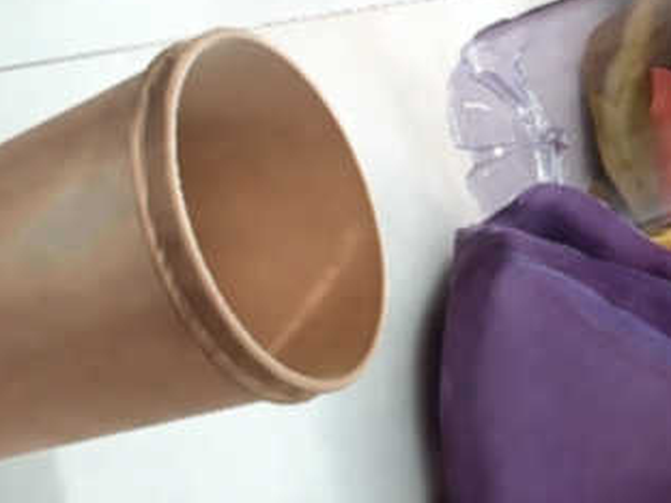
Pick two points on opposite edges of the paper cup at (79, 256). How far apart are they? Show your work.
True size ~ 6.1 cm
Edge pixels: (35, 124), (137, 429)
Apparent size = sqrt((137 - 35)**2 + (429 - 124)**2) = 322 px
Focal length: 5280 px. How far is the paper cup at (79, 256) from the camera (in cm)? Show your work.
Depth = focal length * true size / apparent size = 5280 * 6.1 / 322 = 100.0 cm
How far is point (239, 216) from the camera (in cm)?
104.1
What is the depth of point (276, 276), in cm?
103.7
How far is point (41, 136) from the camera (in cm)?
100.6
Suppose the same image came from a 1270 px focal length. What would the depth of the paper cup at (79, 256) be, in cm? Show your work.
Depth = focal length * true size / apparent size = 1270 * 6.1 / 322 = 24.1 cm
